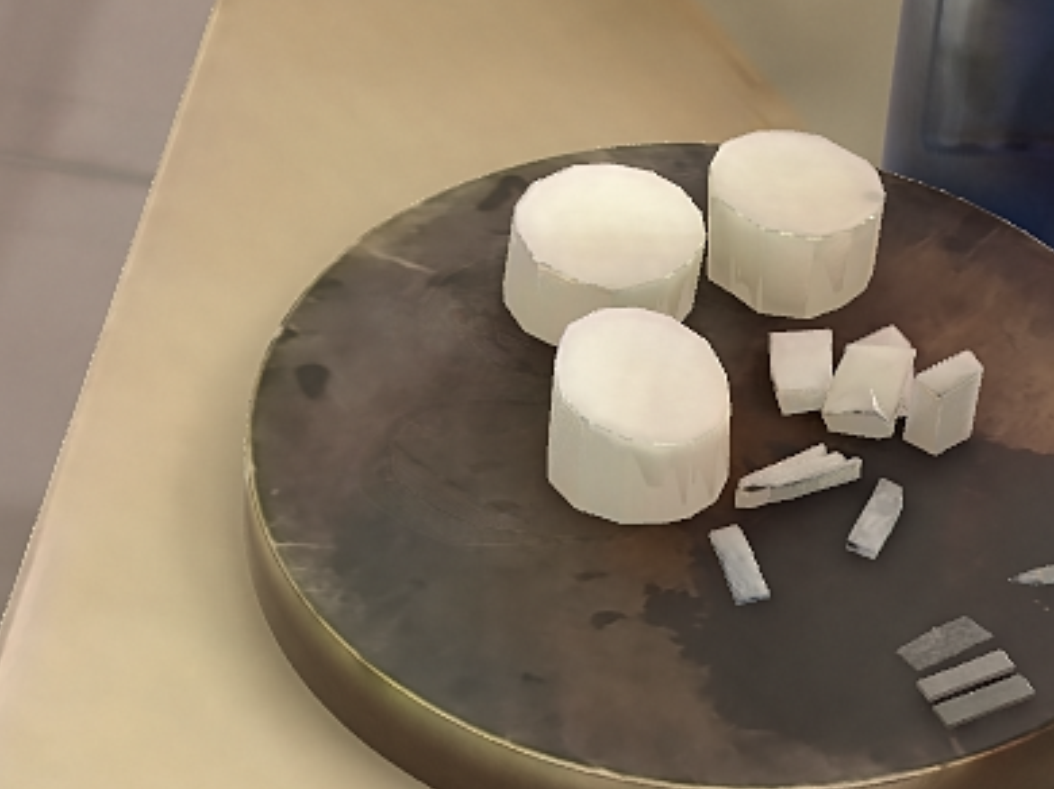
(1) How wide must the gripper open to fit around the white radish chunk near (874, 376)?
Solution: 0.02 m
